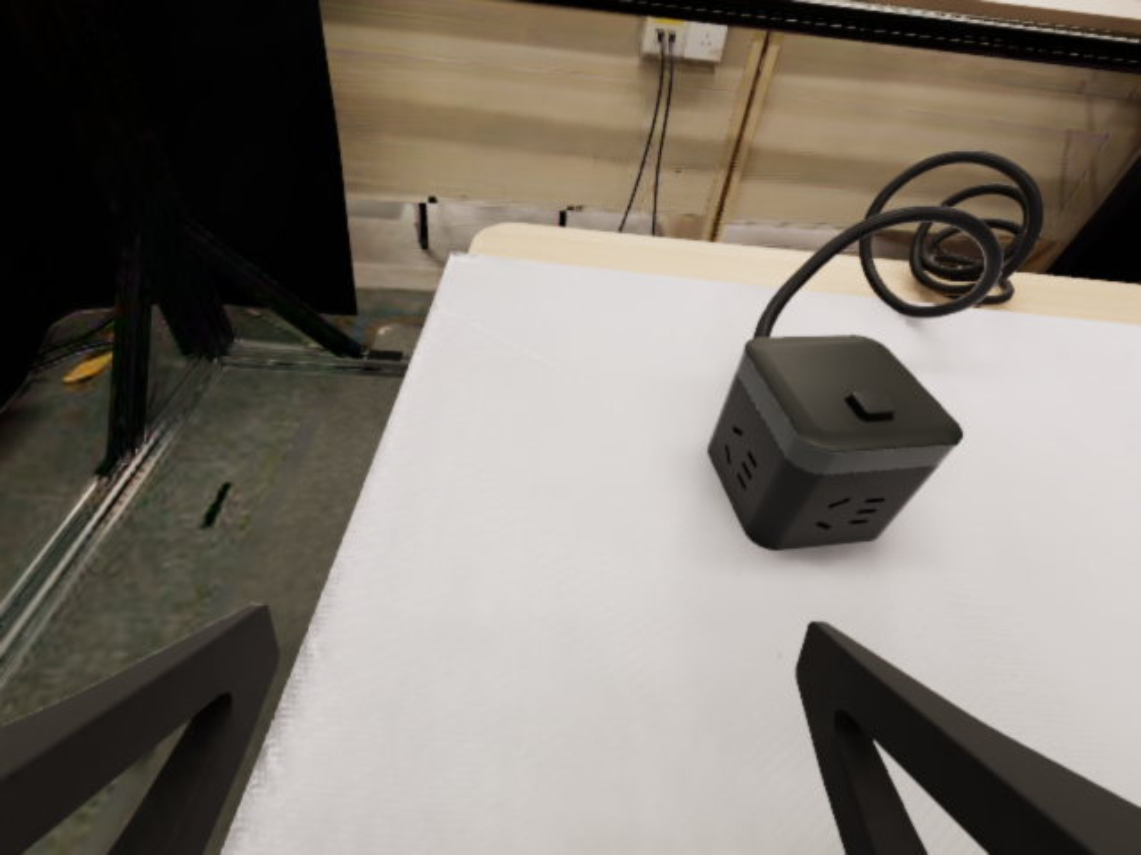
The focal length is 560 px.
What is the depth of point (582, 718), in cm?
16.2
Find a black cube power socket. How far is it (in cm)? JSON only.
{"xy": [787, 455], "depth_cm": 18.4}
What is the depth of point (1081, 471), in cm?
26.1
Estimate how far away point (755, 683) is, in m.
0.174
